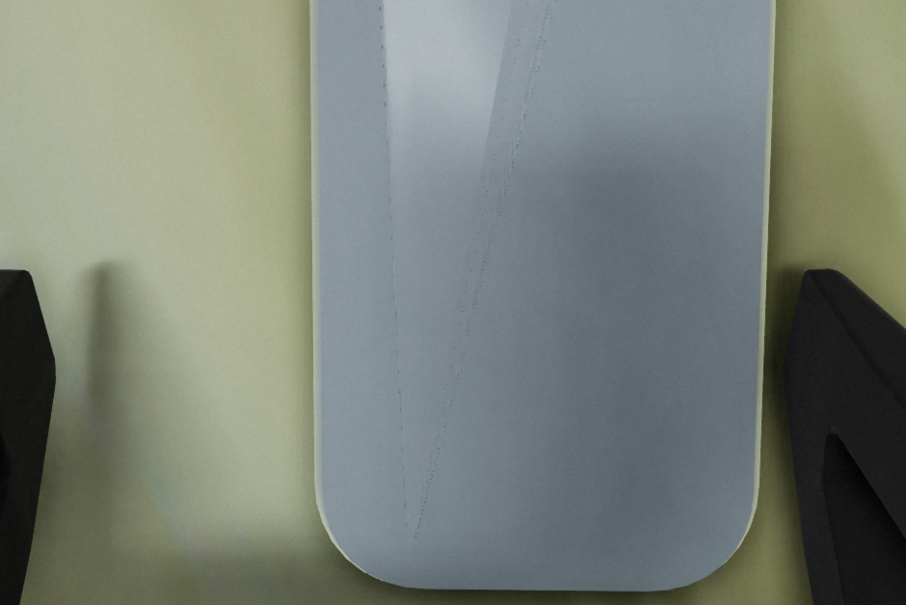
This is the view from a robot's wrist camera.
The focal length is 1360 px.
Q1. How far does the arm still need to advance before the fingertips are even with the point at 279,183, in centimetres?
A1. approximately 2.0 cm

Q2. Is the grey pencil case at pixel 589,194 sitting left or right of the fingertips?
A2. right

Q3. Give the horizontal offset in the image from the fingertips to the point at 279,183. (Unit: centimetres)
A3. left by 1.5 cm

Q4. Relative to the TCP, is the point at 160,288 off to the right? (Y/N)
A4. N

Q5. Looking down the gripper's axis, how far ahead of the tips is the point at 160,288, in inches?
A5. approximately 0.6 in

